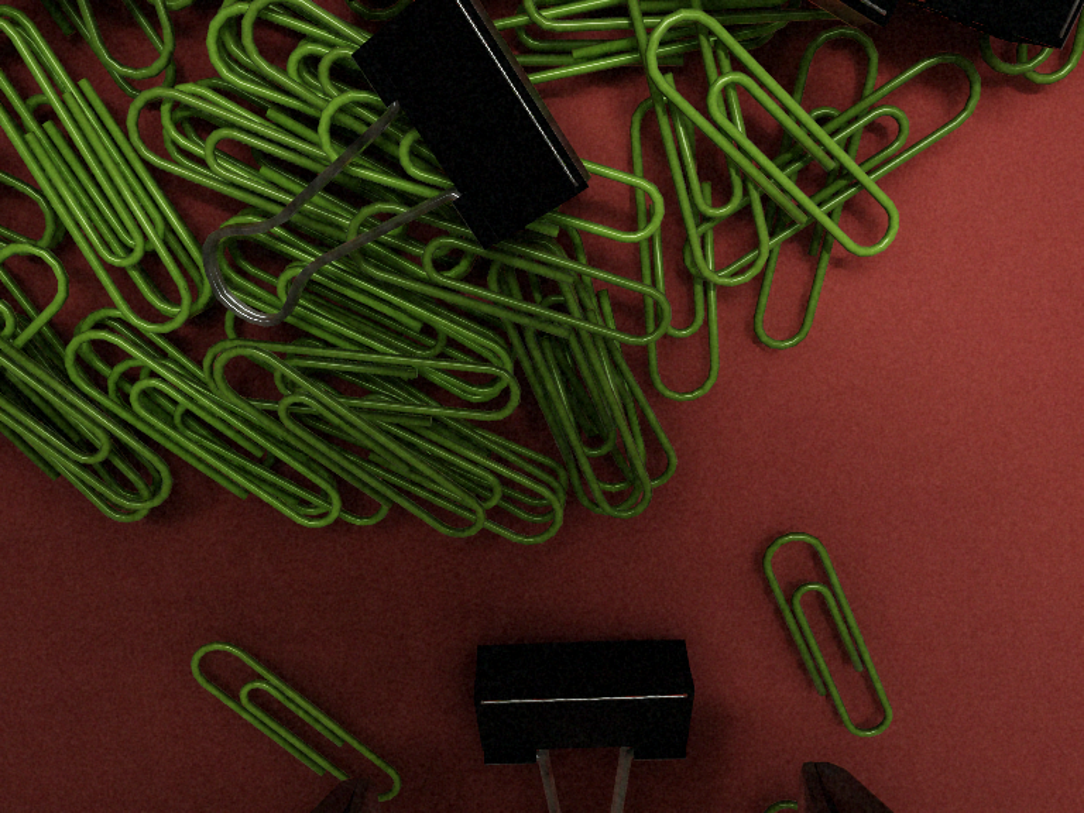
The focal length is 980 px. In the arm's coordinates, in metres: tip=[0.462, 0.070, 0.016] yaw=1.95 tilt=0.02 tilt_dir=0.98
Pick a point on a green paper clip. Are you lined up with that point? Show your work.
Green paper clip: at (592, 67)
Spot straight below the gripper: (576, 720)
Gap right in the image: about 0.005 m
Gap up in the image: about 0.070 m
Image right, in the arm's axes = (cos(yaw), sin(yaw)) = (cos(1.95), sin(1.95)) = (-0.370, 0.929)
Image up, in the arm's axes = (-sin(yaw), cos(yaw)) = (-0.929, -0.370)
Move = gap right * image right + gap up * image up = 0.005 * (-0.370, 0.929) + 0.070 * (-0.929, -0.370) = (-0.067, -0.021) m
Target = tip + move = (0.462, 0.070) + (-0.067, -0.021) = (0.395, 0.049) m
Length of the move = sqrt((-0.067)^2 + (-0.021)^2) = 0.070 m
Lined up (within 0.02 m)? 0.070 >= 0.02, so no
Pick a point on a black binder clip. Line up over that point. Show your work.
Black binder clip: at (621, 673)
Spot straight below the gripper: (576, 720)
Gap right in the image: about 0.005 m
Gap up in the image: about 0.005 m
Image right, in the arm's axes = (cos(yaw), sin(yaw)) = (cos(1.95), sin(1.95)) = (-0.370, 0.929)
Image up, in the arm's axes = (-sin(yaw), cos(yaw)) = (-0.929, -0.370)
Move = gap right * image right + gap up * image up = 0.005 * (-0.370, 0.929) + 0.005 * (-0.929, -0.370) = (-0.006, 0.003) m
Target = tip + move = (0.462, 0.070) + (-0.006, 0.003) = (0.456, 0.073) m
Length of the move = sqrt((-0.006)^2 + 0.003^2) = 0.007 m
Lined up before the move (within 0.02 m)? 0.007 < 0.02, so yes
